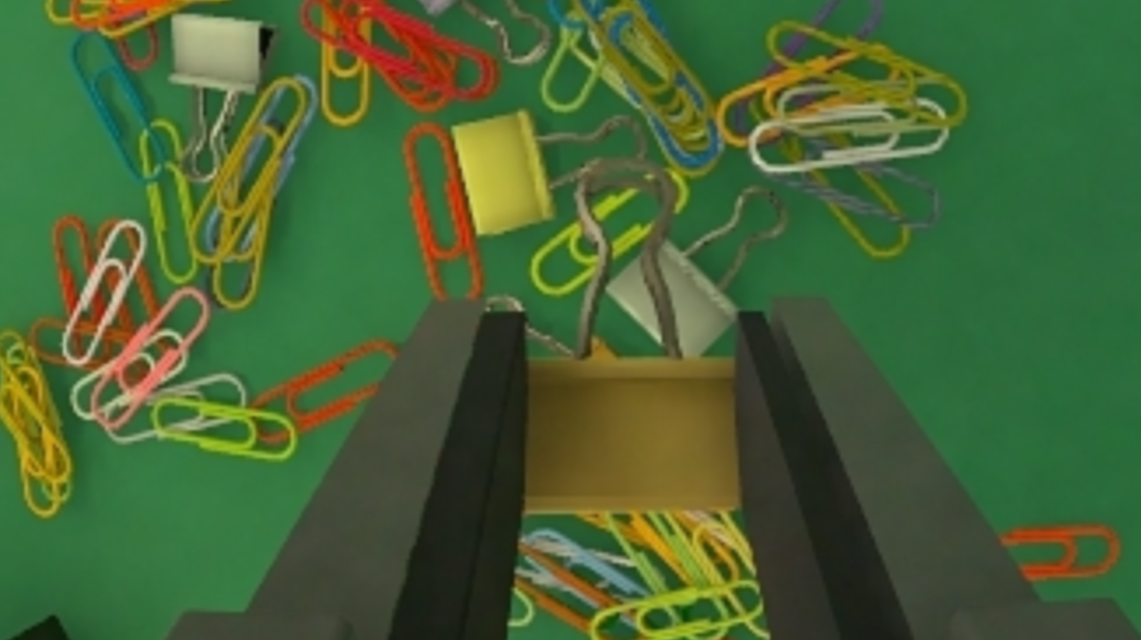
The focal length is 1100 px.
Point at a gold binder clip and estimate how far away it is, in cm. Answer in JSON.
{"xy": [603, 431], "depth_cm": 8.1}
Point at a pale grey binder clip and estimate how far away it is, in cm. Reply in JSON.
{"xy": [236, 64], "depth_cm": 16.4}
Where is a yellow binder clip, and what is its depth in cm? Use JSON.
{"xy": [526, 194], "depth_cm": 16.0}
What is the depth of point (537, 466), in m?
0.079
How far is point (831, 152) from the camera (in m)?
0.150
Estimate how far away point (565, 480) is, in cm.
7.8
